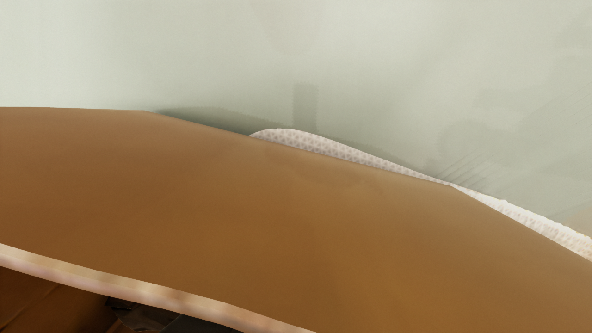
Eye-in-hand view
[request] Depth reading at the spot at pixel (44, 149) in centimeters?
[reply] The spot at pixel (44, 149) sits about 4.0 cm away.
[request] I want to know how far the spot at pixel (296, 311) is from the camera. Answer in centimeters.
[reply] The camera is 2.2 cm from the spot at pixel (296, 311).
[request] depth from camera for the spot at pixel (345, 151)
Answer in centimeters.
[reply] The camera is 10.7 cm from the spot at pixel (345, 151).
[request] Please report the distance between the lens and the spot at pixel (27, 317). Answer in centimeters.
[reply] Around 7.6 cm.
